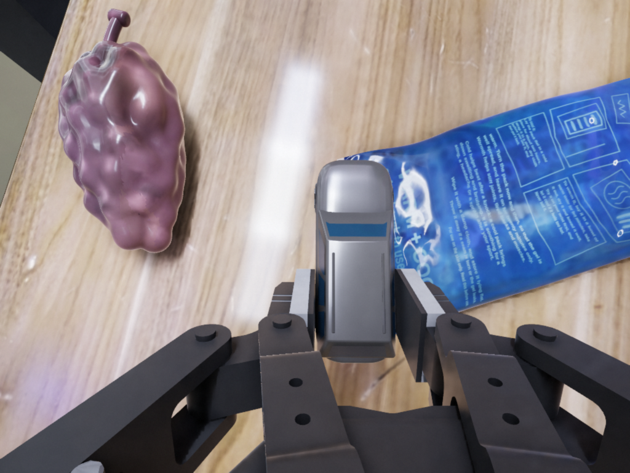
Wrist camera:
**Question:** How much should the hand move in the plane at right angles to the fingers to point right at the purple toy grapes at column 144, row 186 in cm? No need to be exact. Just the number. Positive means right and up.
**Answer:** [-11, 3]

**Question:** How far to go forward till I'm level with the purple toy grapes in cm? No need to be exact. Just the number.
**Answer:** 9

